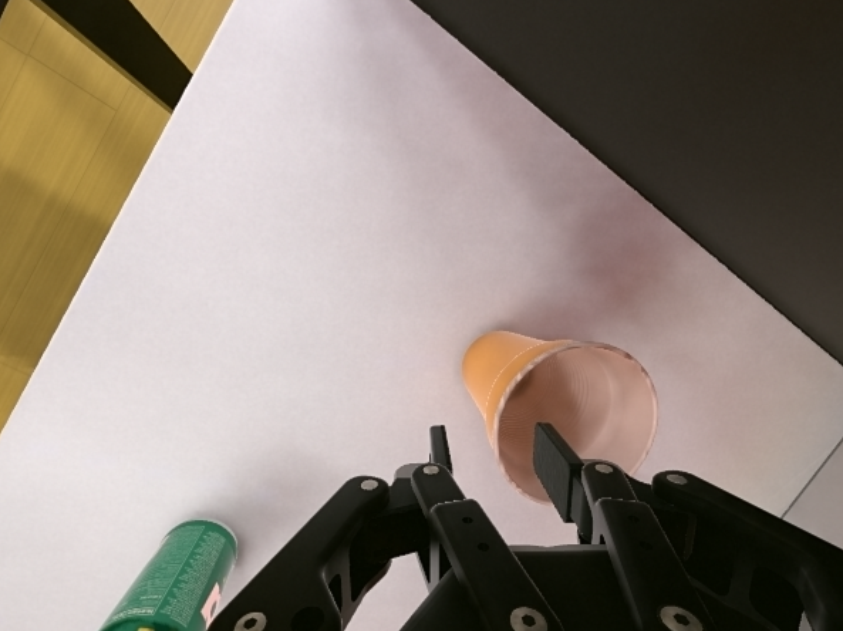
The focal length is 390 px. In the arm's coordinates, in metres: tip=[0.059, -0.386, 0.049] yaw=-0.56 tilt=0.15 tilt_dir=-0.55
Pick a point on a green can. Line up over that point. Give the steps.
Green can: at (176, 603)
Spot straight below the gripper: (429, 363)
Offset right in the picture ~ -0.161 m
Offset up in the picture ~ -0.113 m
Picture right, in the arm's axes = (cos(yaw), sin(yaw)) = (cos(-0.56), sin(-0.56)) = (0.847, -0.531)
Picture up, in the arm's axes = (-sin(yaw), cos(yaw)) = (0.531, 0.847)
Move = offset right * picture right + offset up * picture up = -0.161 * (0.847, -0.531) + (-0.113) * (0.531, 0.847) = (-0.196, -0.010) m
Goal = tip + move = (0.059, -0.386) + (-0.196, -0.010) = (-0.137, -0.396) m
Length of the move = sqrt((-0.196)**2 + (-0.010)**2) = 0.196 m
Lined up before the move (within 0.02 m)? 0.196 >= 0.02, so no
